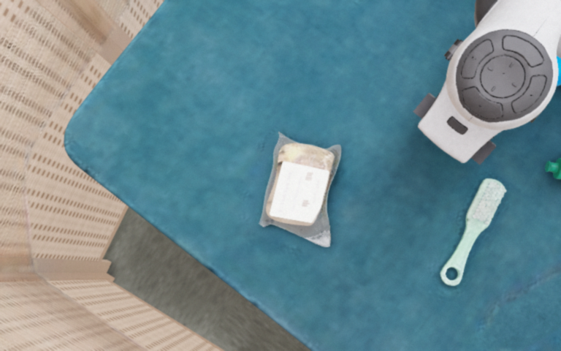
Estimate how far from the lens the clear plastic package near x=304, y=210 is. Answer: 828 mm
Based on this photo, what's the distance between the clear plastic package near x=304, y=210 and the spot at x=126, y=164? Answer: 281 mm
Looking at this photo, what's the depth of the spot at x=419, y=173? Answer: 860 mm
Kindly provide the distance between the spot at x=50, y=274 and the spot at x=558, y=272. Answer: 996 mm
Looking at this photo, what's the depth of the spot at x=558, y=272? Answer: 827 mm
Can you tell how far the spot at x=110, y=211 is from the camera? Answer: 1475 mm
